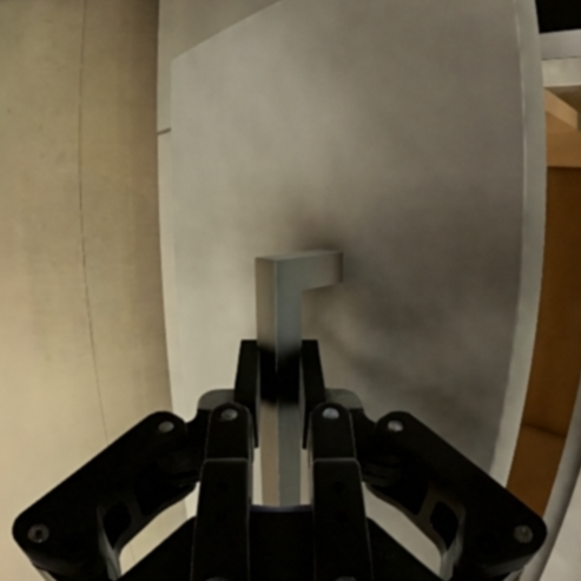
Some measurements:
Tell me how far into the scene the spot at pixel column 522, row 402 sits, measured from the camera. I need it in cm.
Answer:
13.6 centimeters
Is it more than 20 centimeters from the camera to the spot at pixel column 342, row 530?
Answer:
no
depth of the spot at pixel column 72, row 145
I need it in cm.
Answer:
61.3 centimeters
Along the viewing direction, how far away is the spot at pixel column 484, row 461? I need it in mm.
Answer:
132 millimeters
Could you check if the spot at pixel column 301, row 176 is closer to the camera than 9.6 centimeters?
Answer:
no
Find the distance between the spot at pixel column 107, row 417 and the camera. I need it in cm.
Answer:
72.1 centimeters
